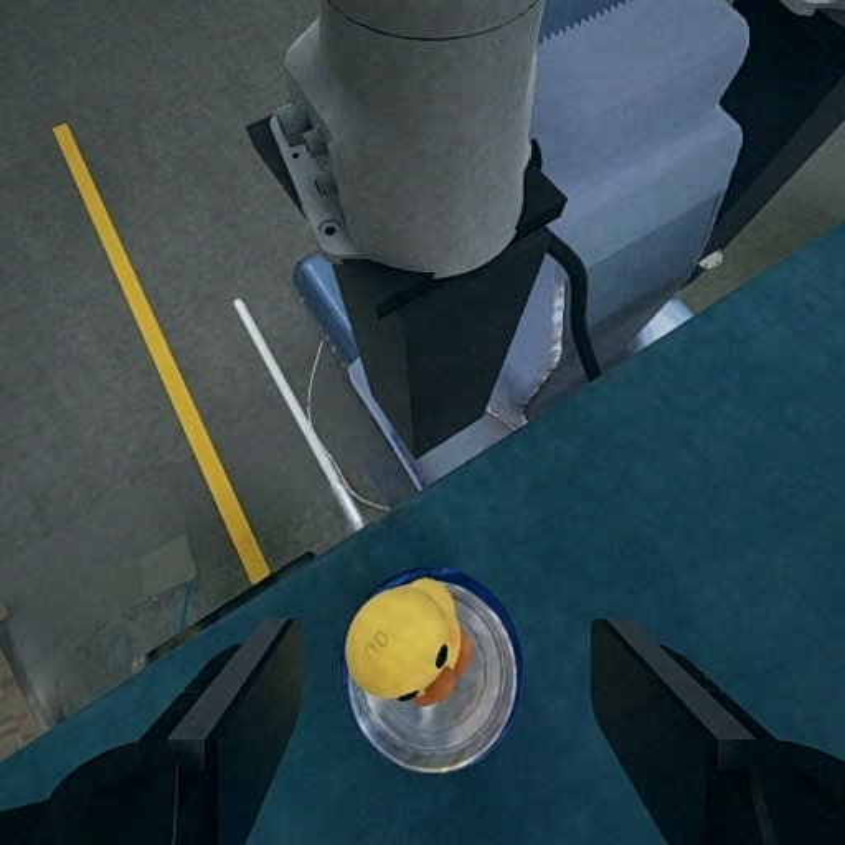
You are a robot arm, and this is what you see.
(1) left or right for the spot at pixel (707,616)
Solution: Right.
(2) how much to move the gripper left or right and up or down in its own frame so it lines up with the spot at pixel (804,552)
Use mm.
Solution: 227 mm to the right, 30 mm down.
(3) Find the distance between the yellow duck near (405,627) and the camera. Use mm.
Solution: 117 mm.
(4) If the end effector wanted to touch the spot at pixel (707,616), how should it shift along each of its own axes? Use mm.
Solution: 160 mm to the right, 64 mm down, 161 mm forward.
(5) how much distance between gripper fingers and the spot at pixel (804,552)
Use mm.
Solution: 286 mm.
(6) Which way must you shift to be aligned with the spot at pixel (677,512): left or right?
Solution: Right.
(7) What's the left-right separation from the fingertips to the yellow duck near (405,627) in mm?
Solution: 10 mm to the left.
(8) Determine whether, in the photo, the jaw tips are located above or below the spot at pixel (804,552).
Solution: Below.
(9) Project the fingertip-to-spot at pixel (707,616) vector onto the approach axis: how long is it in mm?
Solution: 161 mm.
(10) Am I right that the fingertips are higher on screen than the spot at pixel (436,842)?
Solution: Yes.
